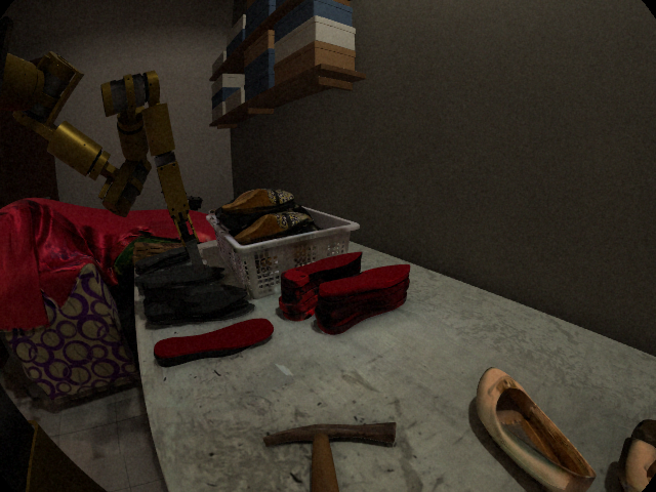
### If I drew a straight line from the hammer at pixel 322,476 to the brown shoe form at pixel 257,198, how long would it be? Tell me briefly.
Around 59.7 centimetres.

### Would you say the white plastic basket at pixel 288,250 or the purple circle patterned covering at pixel 78,360 is farther from the camera? Tell me briefly.
The purple circle patterned covering.

### Now find how far the red shoe sole at pixel 218,338 is from the purple circle patterned covering at pixel 78,360. Tell me briefly.
roughly 96.3 centimetres

### Which is closest to the camera between the brown shoe form at pixel 257,198 and the hammer at pixel 322,476? Tell me briefly.
The hammer sits closer.

### What's the camera depth reading for the point at 617,130? Tell me briefly.
Approximately 29.5 centimetres.

### Measure how far the point at 354,381 and the white plastic basket at pixel 288,250 are from each other. Tell me briefly.
They're about 34.9 centimetres apart.

